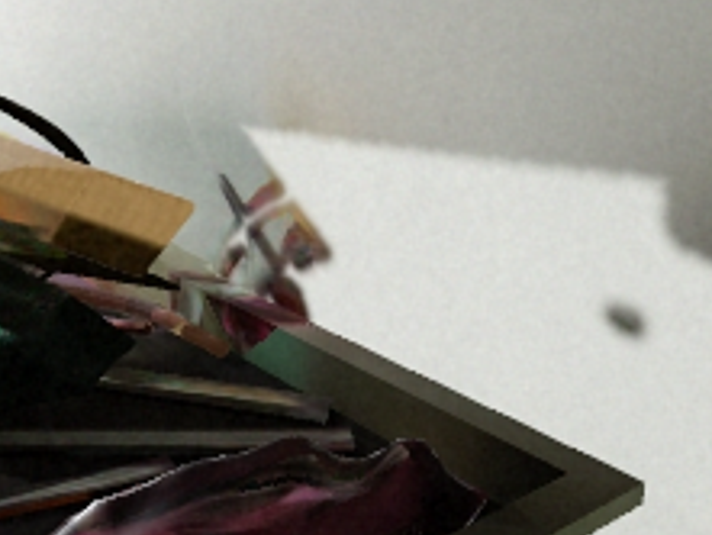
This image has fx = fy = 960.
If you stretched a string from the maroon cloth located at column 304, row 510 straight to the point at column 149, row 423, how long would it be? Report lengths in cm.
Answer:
Estimated: 15.1 centimeters.
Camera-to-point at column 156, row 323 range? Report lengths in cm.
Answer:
70.4 centimeters from the camera.
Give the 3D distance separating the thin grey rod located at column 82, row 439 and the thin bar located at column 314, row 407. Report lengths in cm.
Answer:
14.1 centimeters or so.
